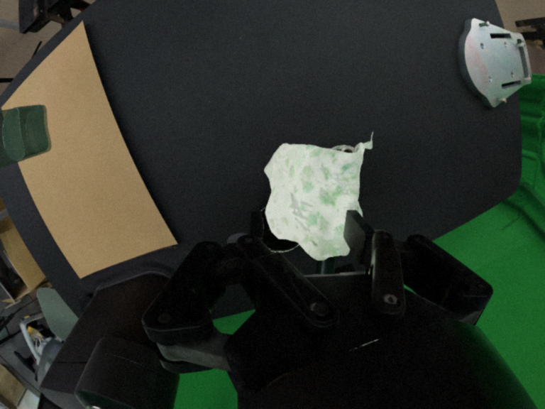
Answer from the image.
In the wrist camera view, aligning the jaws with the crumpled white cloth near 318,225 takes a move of 2cm to the right and 3cm down.
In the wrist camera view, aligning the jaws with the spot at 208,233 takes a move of 12cm to the left and 13cm down.
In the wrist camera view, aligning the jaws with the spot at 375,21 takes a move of 16cm to the right and 24cm up.
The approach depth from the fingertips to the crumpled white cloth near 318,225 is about 5cm.
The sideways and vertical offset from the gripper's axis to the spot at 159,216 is 20cm to the left and 9cm down.
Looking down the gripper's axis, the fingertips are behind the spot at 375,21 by 23cm.
